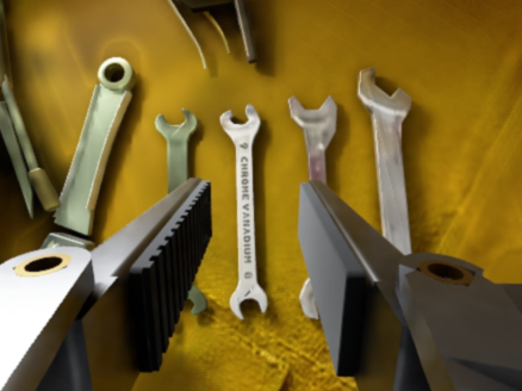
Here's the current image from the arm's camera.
If we only count the gripper's forward direction, how far is the silver adjustable wrench seen at (99, 118) from the fingertips (m)?

Around 0.080 m forward.

Vertically, in the gripper's view, how far is the surface at (280, 76) from the jaws' center line (m)?

Should be 0.052 m up.

how far forward along the gripper's pointing direction is the open end wrench seen at (321, 135) relative to the finger tips
[m]

The open end wrench seen at (321, 135) is 0.078 m ahead.

I need to line up with the surface at (280, 76). How far sideways (m)?

Just about 0.013 m to the right.

What's the lateral misalignment of the small open end wrench seen at (176, 132) relative to the jaws (m)?

I'd say 0.047 m to the left.

Estimate how far the silver adjustable wrench seen at (99, 118) sits to the left or right of the gripper tips. [m]

Estimate: 0.091 m to the left.

